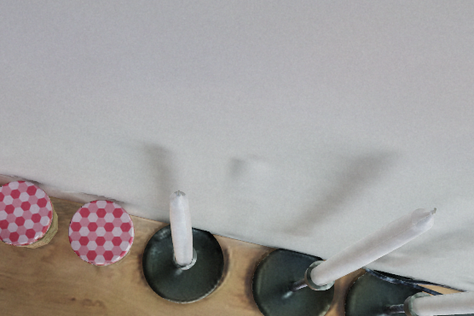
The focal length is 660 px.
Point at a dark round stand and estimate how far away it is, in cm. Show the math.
Position in the image: (298, 295)
Endpoints: (252, 280), (332, 299)
Size in the image = √((332 − 252)² + (299 − 280)²) = 82 px
Physical size ≈ 11.7 cm
Depth = focal length × physical size ÷ size in the image = 660 × 11.7 ÷ 82 = 94.2 cm
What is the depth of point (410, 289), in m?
0.947
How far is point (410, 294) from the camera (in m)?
0.945
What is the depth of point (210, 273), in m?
0.950
